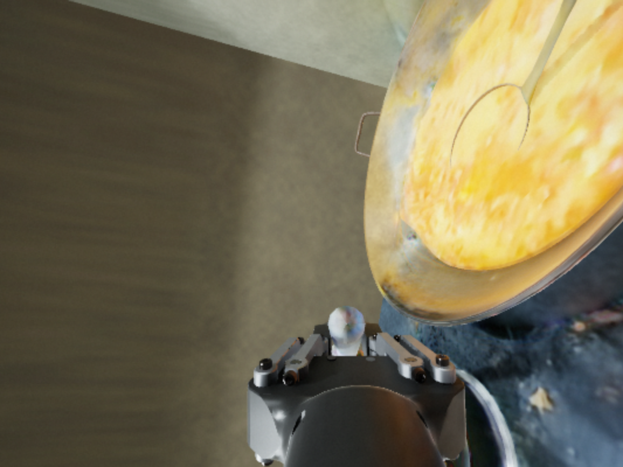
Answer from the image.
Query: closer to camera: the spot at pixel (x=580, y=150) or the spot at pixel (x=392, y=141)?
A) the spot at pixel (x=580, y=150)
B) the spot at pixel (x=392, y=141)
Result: A)
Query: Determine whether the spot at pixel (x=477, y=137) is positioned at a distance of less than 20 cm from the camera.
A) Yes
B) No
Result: B)
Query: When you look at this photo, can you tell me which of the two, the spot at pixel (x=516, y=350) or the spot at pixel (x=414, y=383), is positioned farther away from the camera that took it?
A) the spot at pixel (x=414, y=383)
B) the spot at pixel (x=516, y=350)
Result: B)
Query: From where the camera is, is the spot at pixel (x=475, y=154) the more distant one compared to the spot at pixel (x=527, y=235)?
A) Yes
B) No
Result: A)
